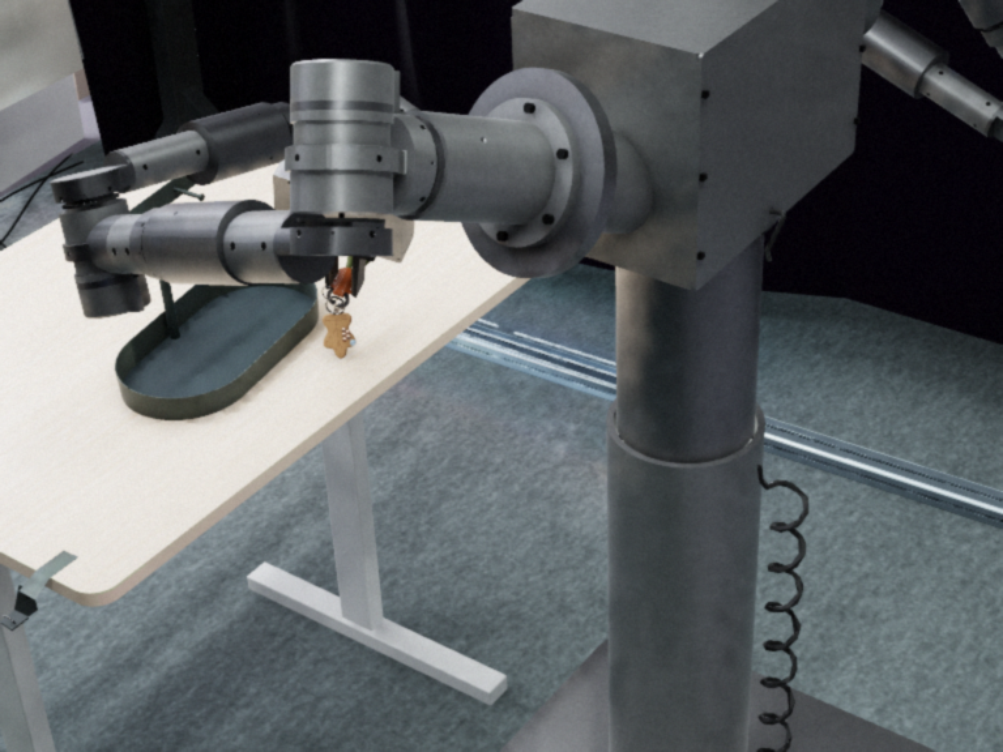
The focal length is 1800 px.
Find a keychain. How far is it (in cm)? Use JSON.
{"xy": [336, 341], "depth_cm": 208.3}
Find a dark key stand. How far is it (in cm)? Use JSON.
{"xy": [225, 329], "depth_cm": 215.1}
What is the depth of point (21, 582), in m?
2.935
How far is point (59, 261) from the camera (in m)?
2.302
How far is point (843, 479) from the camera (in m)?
3.095
